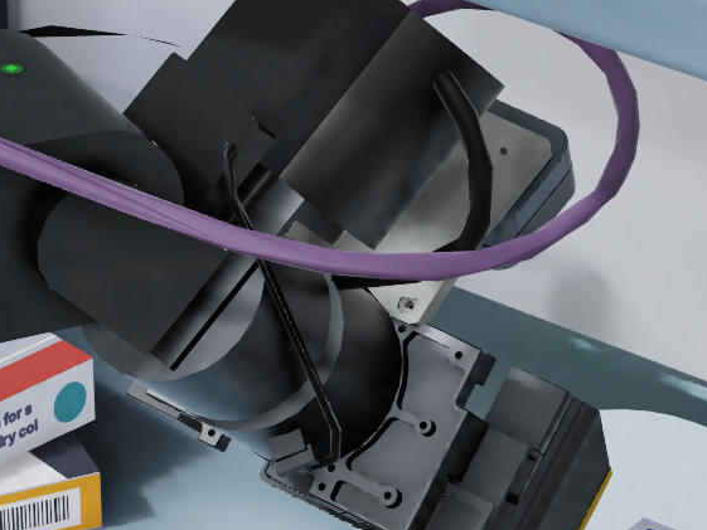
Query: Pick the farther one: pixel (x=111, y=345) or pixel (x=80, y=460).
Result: pixel (x=80, y=460)
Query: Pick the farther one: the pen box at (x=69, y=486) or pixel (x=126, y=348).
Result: the pen box at (x=69, y=486)
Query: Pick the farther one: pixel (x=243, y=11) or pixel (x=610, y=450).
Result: pixel (x=610, y=450)
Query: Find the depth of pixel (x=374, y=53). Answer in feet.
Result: 4.1 feet
